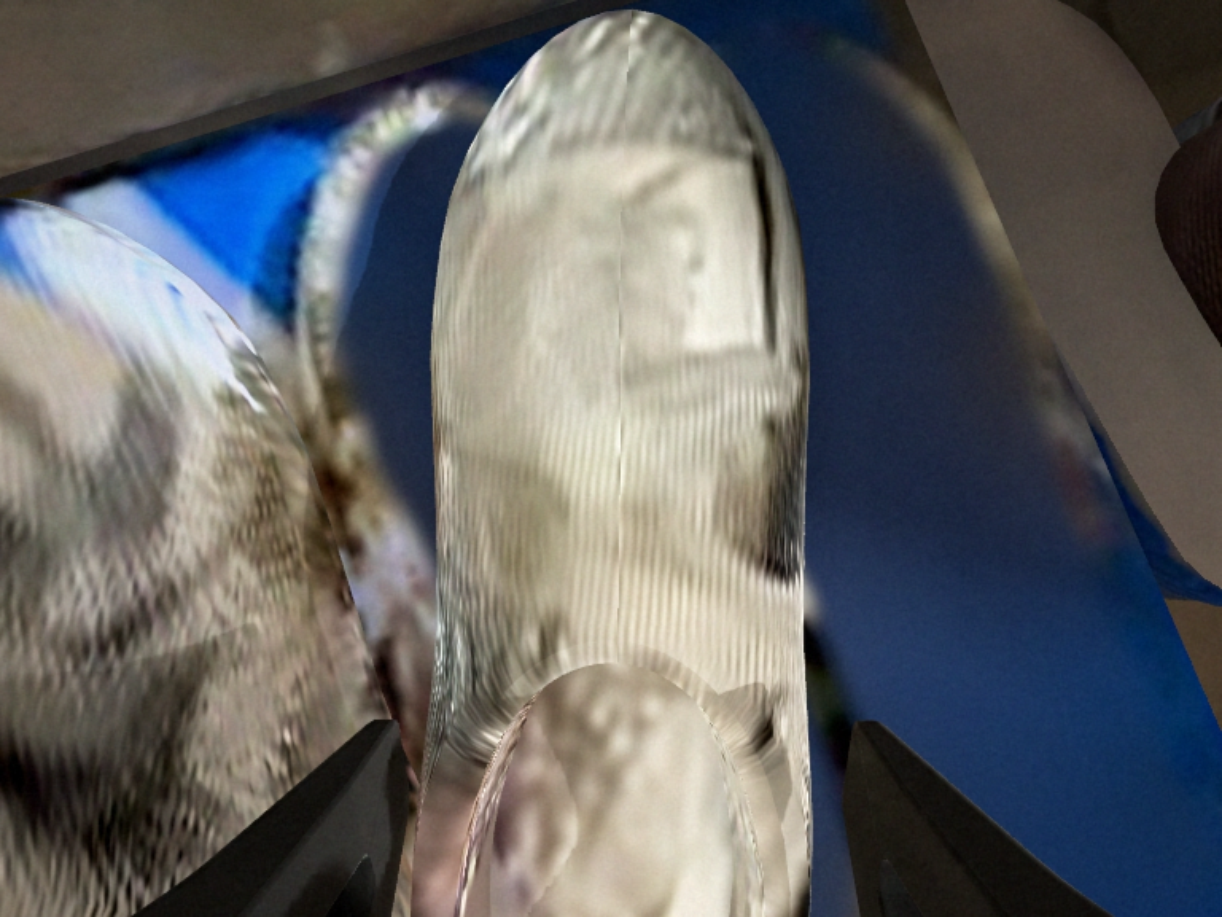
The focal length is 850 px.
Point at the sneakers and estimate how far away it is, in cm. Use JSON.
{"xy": [559, 604], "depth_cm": 11.2}
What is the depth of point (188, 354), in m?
0.171
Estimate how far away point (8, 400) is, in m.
0.156
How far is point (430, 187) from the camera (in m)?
0.208
